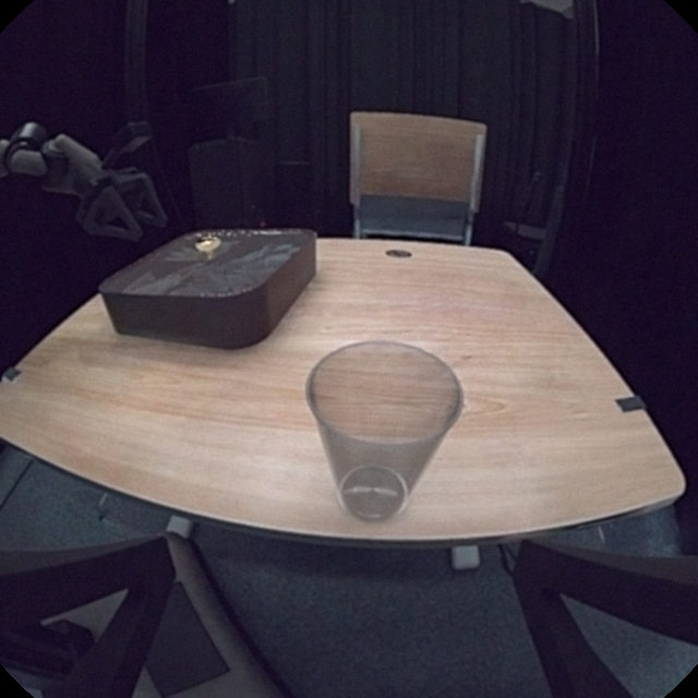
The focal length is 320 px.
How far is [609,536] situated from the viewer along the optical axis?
62.0 cm

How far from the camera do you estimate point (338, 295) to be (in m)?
0.435

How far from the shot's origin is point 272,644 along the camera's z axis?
0.484m

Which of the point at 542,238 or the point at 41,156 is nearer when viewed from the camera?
the point at 41,156

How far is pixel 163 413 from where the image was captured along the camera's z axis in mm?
248

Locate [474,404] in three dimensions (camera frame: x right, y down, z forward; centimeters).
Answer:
(10.9, 4.8, 26.3)

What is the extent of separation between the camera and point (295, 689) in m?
0.396

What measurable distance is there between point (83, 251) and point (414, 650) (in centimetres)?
195.0

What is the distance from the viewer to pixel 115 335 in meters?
0.355

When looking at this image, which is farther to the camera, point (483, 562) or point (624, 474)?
point (483, 562)

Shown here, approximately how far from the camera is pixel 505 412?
253 millimetres

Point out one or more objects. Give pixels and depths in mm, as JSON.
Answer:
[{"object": "clear cup", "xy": [393, 405], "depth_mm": 189}, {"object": "clear box lid", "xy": [203, 273], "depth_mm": 357}, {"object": "brown tea box", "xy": [233, 320], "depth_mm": 305}]

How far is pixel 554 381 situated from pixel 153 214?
1.868 m

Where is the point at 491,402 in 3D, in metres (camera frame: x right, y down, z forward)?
(0.125, 0.047, 0.263)

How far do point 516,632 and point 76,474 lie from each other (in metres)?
0.869

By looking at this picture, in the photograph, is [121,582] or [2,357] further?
[2,357]

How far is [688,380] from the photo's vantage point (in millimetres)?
682

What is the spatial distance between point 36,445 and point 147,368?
5.96 inches
